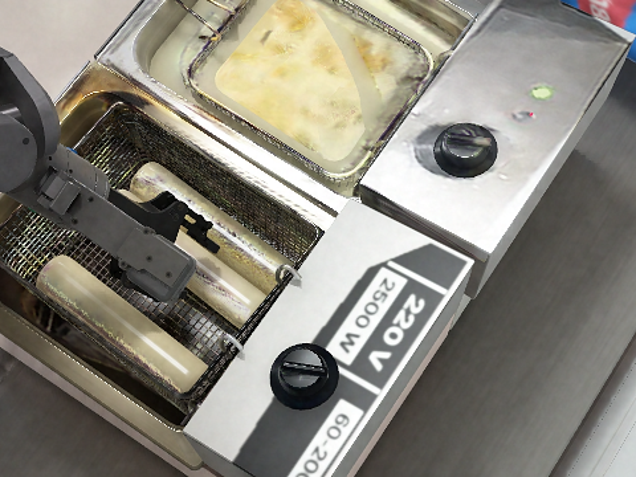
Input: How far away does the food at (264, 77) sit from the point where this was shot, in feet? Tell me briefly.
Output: Seen from the camera, the food at (264, 77) lies at a depth of 4.1 feet.
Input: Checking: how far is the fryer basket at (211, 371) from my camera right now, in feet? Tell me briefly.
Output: The z-distance from the camera to the fryer basket at (211, 371) is 3.5 feet.
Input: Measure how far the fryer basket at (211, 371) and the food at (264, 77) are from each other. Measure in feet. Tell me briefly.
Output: Going straight from the fryer basket at (211, 371) to the food at (264, 77) covers 1.1 feet.
